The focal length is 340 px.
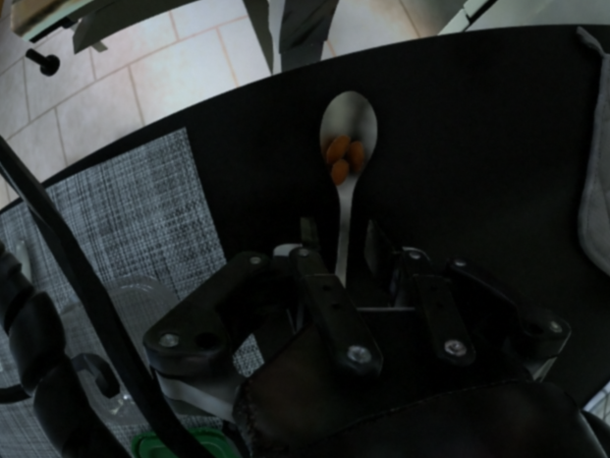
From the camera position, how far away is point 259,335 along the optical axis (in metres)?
0.201

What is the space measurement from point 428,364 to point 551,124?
0.241 meters

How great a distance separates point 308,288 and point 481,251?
16.4cm

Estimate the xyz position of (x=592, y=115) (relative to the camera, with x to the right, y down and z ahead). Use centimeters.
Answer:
(25.9, -10.3, 21.1)

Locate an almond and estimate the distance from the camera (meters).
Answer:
(336, 150), 0.186 meters

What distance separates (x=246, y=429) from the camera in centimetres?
6.2

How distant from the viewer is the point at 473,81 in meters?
0.201

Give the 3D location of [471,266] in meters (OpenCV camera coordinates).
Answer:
(0.067, 0.015, 0.122)

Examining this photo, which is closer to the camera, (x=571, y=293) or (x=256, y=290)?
(x=256, y=290)

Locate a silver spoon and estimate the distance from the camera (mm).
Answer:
(353, 122), 190 mm

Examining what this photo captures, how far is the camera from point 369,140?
19.2 cm

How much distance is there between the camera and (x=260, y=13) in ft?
2.601

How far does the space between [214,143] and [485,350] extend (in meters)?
0.176

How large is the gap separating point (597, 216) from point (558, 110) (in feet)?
0.305

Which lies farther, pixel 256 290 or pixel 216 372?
pixel 256 290

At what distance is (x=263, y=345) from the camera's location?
20.1 cm

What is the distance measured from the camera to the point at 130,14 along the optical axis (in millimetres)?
280

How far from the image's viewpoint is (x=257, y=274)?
0.113m
